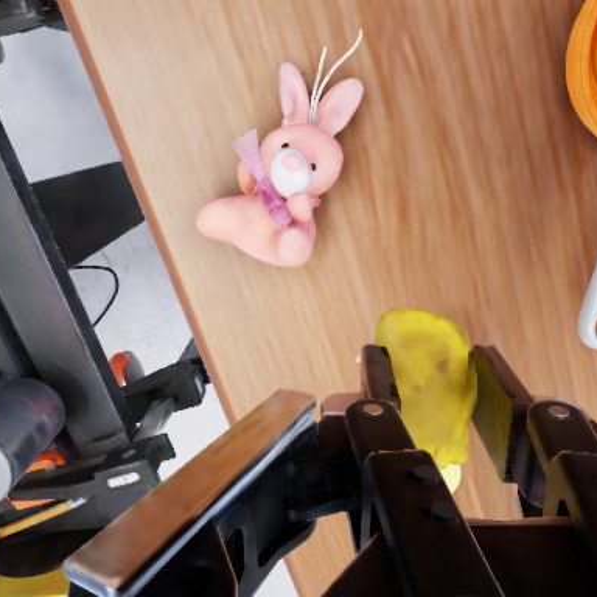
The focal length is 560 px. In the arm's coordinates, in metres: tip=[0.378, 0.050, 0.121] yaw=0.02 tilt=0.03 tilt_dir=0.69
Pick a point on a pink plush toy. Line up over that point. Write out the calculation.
Pink plush toy: at (286, 207)
Spot straight below the gripper: (383, 276)
Offset right in the picture: about -0.045 m
Offset up in the picture: about 0.038 m
Picture right, in the arm's axes = (cos(yaw), sin(yaw)) = (cos(0.02), sin(0.02)) = (1.000, 0.020)
Picture up, in the arm's axes = (-sin(yaw), cos(yaw)) = (-0.020, 1.000)
Move = offset right * picture right + offset up * picture up = -0.045 * (1.000, 0.020) + 0.038 * (-0.020, 1.000) = (-0.046, 0.037) m
Target = tip + move = (0.378, 0.050) + (-0.046, 0.037) = (0.332, 0.087) m
Distance to move = sqrt((-0.046)^2 + 0.037^2) = 0.059 m
Lined up already (within 0.02 m)? 0.059 >= 0.02, so no
